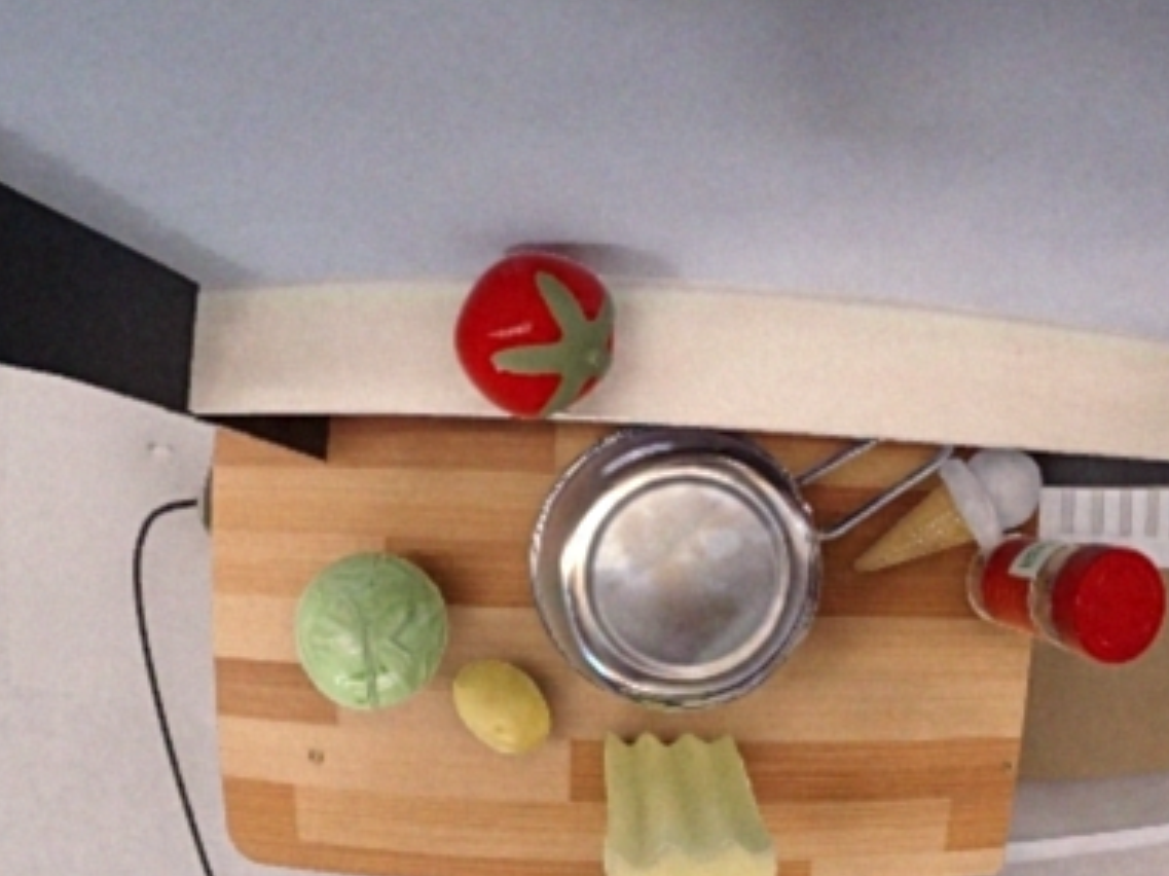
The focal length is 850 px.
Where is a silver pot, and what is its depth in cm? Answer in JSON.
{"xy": [707, 538], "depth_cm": 31.8}
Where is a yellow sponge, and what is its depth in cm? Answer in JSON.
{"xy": [689, 797], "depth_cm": 31.1}
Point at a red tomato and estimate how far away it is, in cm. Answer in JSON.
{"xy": [556, 309], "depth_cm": 19.0}
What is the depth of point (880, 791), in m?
0.381
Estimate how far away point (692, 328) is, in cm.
23.2
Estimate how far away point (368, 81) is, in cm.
11.0
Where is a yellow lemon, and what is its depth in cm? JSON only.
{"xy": [501, 723], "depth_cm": 33.5}
